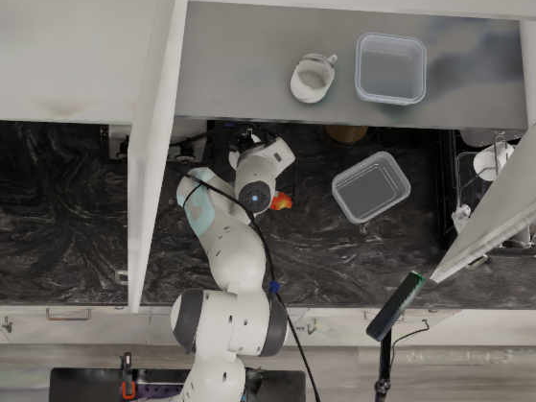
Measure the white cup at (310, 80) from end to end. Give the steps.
Actual size: about 10.5 cm
Opposite edges: (303, 101), (321, 55)
Size in the image = sqrt((321 - 303)^2 + (101 - 55)^2) = 49 px
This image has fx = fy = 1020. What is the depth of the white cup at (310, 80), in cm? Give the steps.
Depth = focal length * actual size / size in the image = 1020 * 10.5 / 49 = 218.6 cm
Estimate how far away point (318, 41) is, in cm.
217.0
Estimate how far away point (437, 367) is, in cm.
338.6
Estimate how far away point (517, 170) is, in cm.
196.1
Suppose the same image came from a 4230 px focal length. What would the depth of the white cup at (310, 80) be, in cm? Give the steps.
Depth = focal length * actual size / size in the image = 4230 * 10.5 / 49 = 906.4 cm
